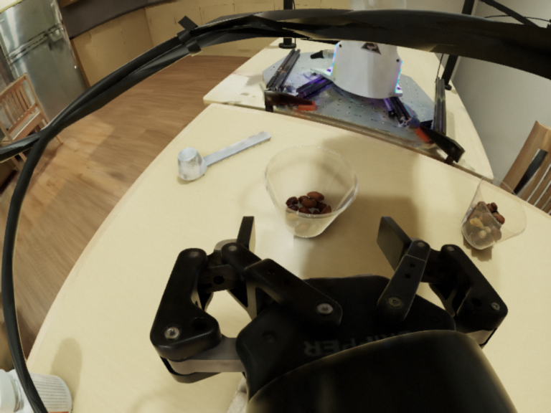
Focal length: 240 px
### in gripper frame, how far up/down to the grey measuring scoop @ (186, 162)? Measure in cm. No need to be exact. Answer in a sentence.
Go 2 cm up.

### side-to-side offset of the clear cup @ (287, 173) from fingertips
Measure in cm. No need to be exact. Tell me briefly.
2 cm left or so.

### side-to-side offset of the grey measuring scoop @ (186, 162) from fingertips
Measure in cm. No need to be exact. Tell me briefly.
14 cm left or so.

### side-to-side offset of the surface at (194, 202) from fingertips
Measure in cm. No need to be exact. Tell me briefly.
13 cm left or so.

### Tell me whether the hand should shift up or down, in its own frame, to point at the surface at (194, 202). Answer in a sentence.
The gripper should go down.

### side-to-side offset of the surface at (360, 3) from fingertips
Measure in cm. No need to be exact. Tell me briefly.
12 cm right or so.

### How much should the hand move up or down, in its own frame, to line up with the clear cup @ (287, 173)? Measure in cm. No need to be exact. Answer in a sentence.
Go 1 cm up.

